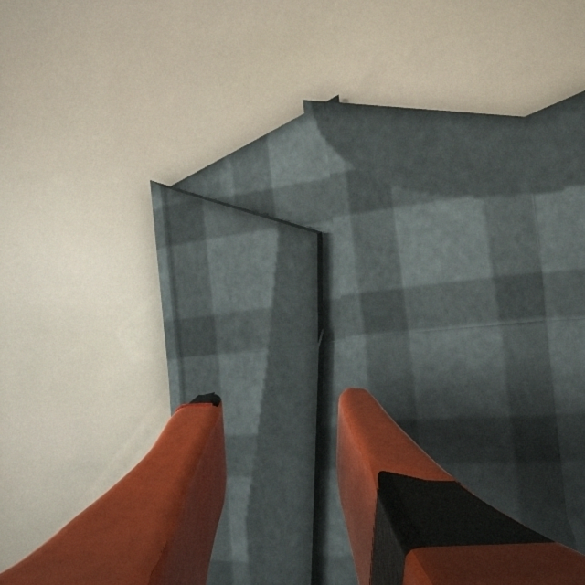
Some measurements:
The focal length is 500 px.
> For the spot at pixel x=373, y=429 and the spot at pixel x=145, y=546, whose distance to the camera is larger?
The spot at pixel x=373, y=429.
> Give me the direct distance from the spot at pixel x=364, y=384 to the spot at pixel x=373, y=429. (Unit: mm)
59 millimeters.
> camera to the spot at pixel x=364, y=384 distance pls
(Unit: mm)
158 millimeters.
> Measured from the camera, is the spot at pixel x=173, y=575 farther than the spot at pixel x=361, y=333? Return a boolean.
False
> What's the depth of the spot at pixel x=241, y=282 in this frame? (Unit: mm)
166 millimeters.
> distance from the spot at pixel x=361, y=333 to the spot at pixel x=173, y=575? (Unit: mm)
101 millimeters.
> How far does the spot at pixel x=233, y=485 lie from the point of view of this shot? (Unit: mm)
163 millimeters.
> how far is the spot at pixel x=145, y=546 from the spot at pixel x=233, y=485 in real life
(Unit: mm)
101 millimeters.
